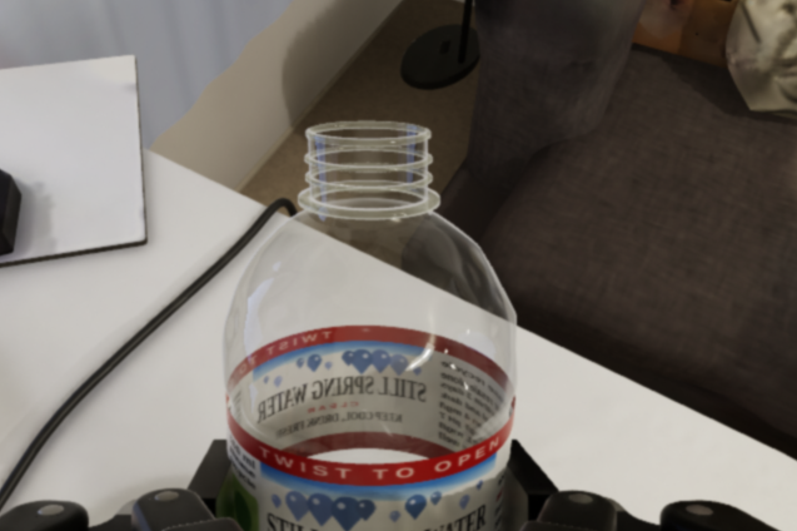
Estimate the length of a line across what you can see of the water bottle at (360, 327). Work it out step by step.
Real size ≈ 6.0 cm
Endpoints: (223, 327), (516, 327)
Apparent size = 516 - 223 = 293 px
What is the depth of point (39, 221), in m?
0.490
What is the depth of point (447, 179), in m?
1.508
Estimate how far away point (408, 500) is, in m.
0.134
